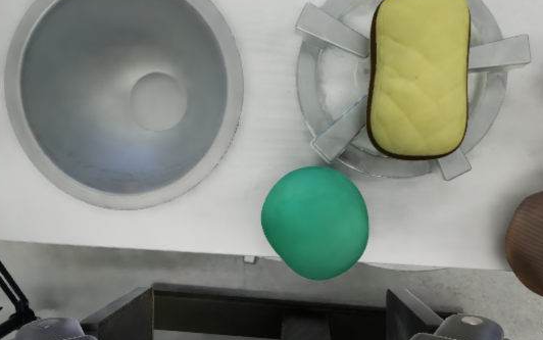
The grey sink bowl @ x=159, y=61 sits 316 mm from the camera.
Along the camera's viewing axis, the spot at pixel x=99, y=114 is 312 mm out.
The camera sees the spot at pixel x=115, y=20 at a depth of 291 mm.
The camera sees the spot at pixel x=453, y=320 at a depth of 80 mm.
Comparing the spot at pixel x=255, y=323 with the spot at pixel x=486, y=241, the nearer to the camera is the spot at pixel x=486, y=241.
